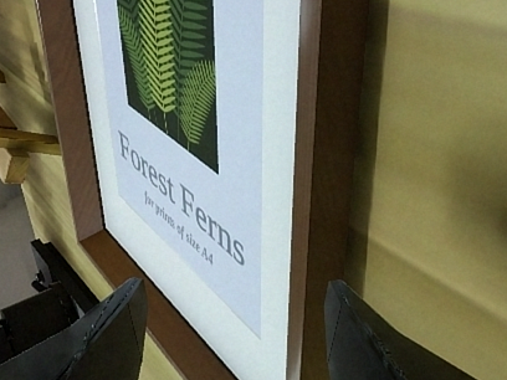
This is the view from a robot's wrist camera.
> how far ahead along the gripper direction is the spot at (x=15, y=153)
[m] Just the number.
0.258
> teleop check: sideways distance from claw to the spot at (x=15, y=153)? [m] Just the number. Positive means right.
-0.178
